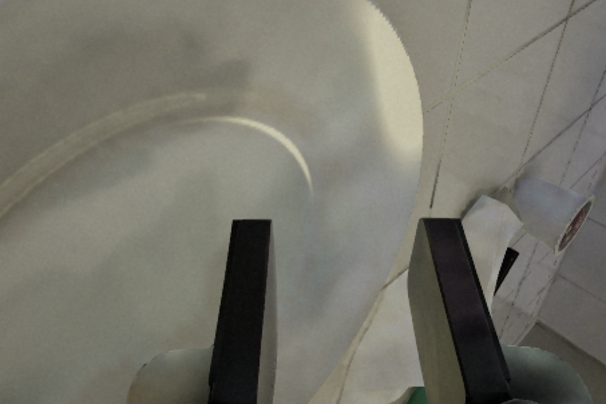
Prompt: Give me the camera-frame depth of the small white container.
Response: 37.2 cm or so.

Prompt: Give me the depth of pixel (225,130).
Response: 14.5 cm or so.

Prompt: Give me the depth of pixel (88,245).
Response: 13.2 cm or so.

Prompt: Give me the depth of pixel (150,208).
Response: 14.0 cm or so.

